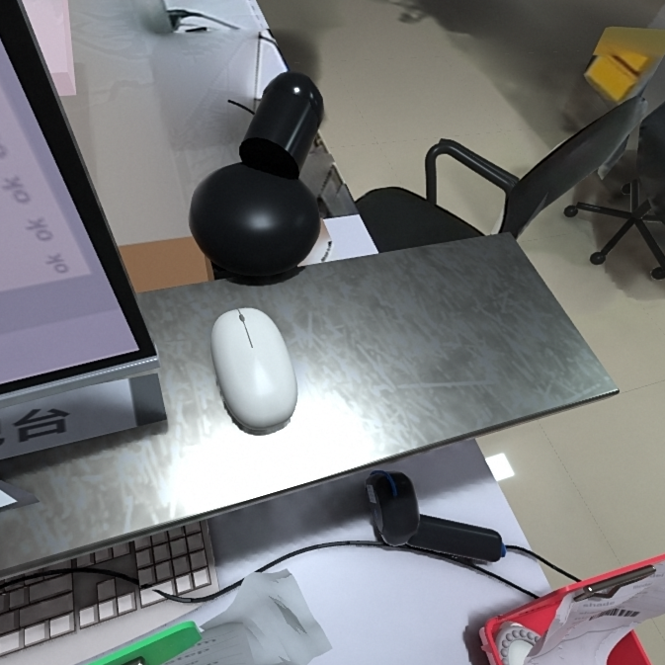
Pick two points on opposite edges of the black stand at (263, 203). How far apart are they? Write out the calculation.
Physical size ≈ 17.2 cm
Endpoints: (220, 266), (324, 118)
Size in pixels = √((324 − 220)² + (266 − 118)²) = 181 px
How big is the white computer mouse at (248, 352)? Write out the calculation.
Physical size ≈ 9.9 cm
Endpoints: (234, 310), (273, 427)
Size in pixels = √((273 − 234)² + (427 − 310)²) = 123 px
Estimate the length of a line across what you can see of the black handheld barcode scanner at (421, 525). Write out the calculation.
Physical size ≈ 15.5 cm
Endpoints: (365, 490), (478, 560)
Size in pixels = √((478 − 365)² + (560 − 490)²) = 133 px
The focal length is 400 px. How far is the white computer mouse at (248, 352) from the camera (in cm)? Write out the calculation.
Depth = focal length × physical size / size in pixels = 400 × 9.9 / 123 = 32.2 cm
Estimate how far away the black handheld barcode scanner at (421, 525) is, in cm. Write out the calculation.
Depth = focal length × physical size / size in pixels = 400 × 15.5 / 133 = 46.6 cm
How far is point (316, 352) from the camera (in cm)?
34.5
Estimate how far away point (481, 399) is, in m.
0.341
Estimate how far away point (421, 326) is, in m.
0.370
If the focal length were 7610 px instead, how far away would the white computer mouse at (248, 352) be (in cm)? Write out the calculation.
Depth = focal length × physical size / size in pixels = 7610 × 9.9 / 123 = 612.5 cm
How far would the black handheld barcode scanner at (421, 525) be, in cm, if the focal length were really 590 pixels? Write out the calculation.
Depth = focal length × physical size / size in pixels = 590 × 15.5 / 133 = 68.8 cm
